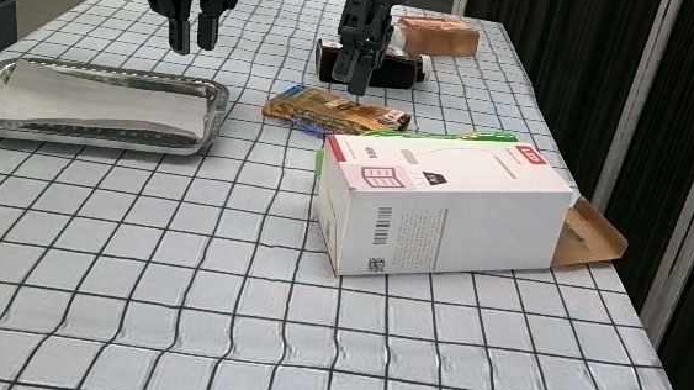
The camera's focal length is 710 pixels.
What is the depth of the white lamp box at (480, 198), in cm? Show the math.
Actual size: about 22.1 cm
Edges: (316, 206), (571, 195)
Size in the image = sqrt((571 - 316)^2 + (206 - 195)^2) = 255 px
Depth = focal length * actual size / size in the image = 710 * 22.1 / 255 = 61.5 cm
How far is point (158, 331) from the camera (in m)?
0.49
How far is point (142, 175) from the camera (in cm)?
67.5
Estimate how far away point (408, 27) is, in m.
1.13
